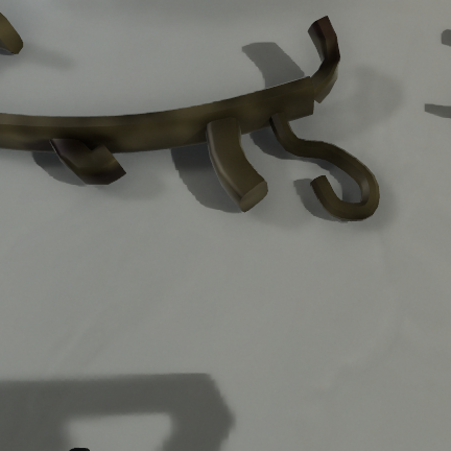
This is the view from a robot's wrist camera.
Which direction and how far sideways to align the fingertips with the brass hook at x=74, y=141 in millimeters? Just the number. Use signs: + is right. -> -71
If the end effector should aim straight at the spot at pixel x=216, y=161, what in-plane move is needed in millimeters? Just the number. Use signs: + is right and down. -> [-27, -40]
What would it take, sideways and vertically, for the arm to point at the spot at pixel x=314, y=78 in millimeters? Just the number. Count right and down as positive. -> [4, -63]
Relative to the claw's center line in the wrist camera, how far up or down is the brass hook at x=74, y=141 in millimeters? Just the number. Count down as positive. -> -45
